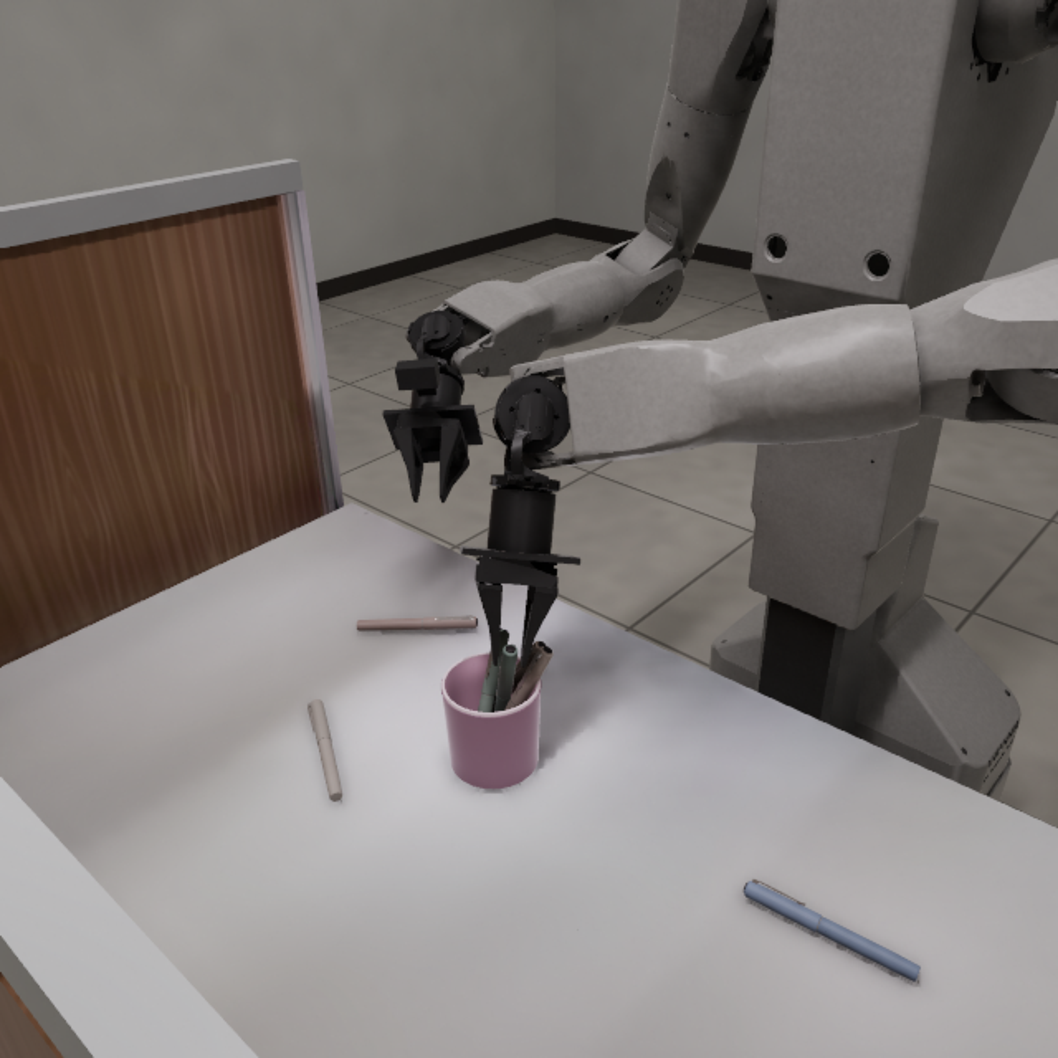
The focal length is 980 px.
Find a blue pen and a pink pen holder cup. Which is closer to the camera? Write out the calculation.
Blue pen: at (825, 926), depth ~ 76.0 cm
Pink pen holder cup: at (471, 733), depth ~ 87.5 cm
Comparison: 76.0 < 87.5
Closer to the camera: blue pen
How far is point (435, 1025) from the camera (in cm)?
70.8
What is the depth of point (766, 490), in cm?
131.4
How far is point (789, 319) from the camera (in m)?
0.783
